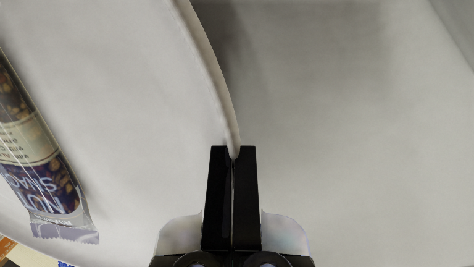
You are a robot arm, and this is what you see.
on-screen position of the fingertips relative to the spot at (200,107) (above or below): below
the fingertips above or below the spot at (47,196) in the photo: above
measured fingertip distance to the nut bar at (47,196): 0.105 m
